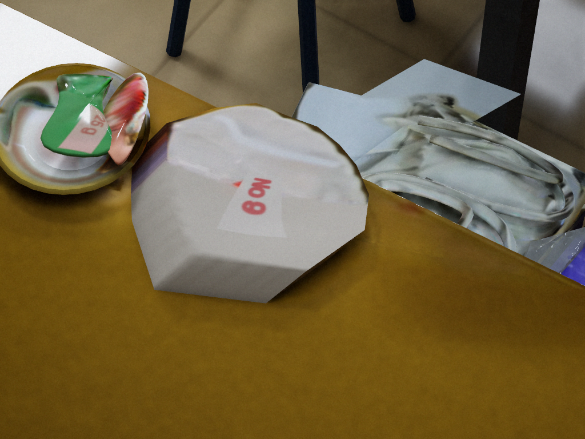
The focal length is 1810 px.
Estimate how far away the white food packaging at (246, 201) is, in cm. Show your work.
Real size ≈ 22.9 cm
Endpoints: (131, 187), (366, 216)
Size in the image = √((366 - 131)² + (216 - 187)²) = 237 px
Depth = focal length · real size / size in the image = 1810 · 22.9 / 237 = 174.9 cm
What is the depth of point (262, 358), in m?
1.643
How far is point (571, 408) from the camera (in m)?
1.611
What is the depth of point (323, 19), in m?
2.906
